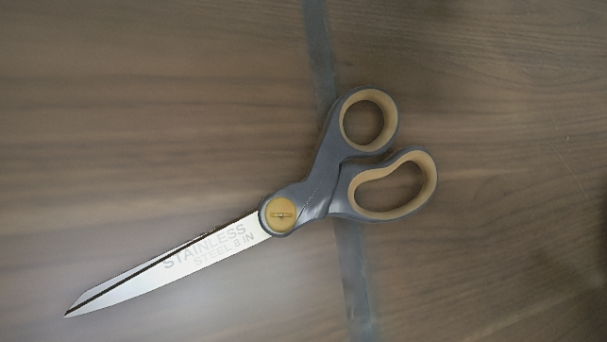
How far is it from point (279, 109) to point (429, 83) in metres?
0.12

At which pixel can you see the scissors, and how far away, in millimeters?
(313,201), 168 millimeters

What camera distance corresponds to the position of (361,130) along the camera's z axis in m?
0.21

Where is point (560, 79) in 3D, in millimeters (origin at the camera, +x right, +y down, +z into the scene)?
(254, -90, 305)

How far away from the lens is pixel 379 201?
0.20 metres

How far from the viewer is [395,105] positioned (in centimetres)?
19.8

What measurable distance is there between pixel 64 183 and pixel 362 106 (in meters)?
0.17

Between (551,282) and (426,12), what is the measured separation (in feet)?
0.77

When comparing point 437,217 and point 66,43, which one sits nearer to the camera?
point 66,43

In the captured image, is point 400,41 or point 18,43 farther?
point 400,41

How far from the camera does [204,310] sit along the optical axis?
15.3 cm

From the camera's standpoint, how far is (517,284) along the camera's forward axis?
0.23 metres

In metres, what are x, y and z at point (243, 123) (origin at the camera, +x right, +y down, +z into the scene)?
(-0.033, -0.026, 0.177)

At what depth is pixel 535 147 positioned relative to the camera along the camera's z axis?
27.0cm

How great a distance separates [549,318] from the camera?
0.24 meters

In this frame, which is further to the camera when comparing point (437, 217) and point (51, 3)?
point (437, 217)

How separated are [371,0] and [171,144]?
175 mm

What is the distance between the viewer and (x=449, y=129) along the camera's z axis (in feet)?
0.77
